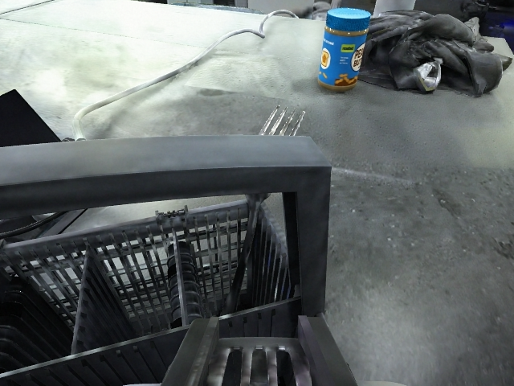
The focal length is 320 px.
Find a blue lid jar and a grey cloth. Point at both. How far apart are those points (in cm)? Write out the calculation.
Blue lid jar: at (340, 75), depth ≈ 57.2 cm
Grey cloth: at (409, 50), depth ≈ 58.5 cm
Offset in the image plane ≈ 14.1 cm
Depth offset = 58.5 − 57.2 = 1.3 cm
Total distance = √(offset in the image plane² + depth offset²) = √(14.1² + 1.3²) = 14.2 cm
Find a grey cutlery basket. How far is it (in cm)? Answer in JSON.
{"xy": [51, 347], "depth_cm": 20.7}
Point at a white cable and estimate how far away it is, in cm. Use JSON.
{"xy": [80, 133], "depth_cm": 44.6}
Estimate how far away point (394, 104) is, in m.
0.561
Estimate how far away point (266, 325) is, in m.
0.162
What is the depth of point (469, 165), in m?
0.431
